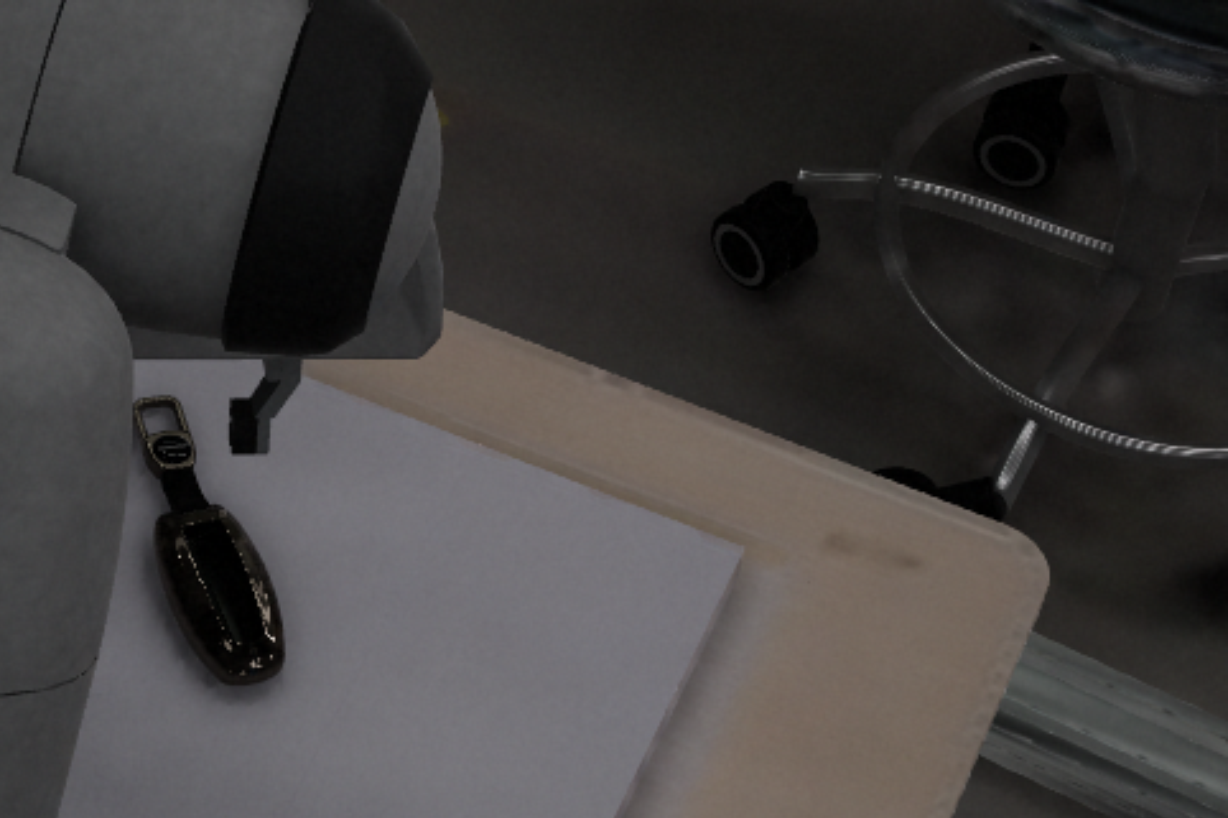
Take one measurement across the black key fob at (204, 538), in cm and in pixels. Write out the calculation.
Real size ≈ 3.9 cm
Opposite edges: (155, 563), (239, 521)
Size in the image = √((239 − 155)² + (563 − 521)²) = 94 px
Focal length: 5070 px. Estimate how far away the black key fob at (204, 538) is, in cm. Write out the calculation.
Depth = focal length × real size / size in the image = 5070 × 3.9 / 94 = 210.4 cm
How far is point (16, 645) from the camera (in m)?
1.344
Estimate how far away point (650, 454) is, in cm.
219.2
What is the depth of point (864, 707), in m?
2.117
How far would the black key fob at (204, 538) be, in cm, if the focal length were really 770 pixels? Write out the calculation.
Depth = focal length × real size / size in the image = 770 × 3.9 / 94 = 31.9 cm
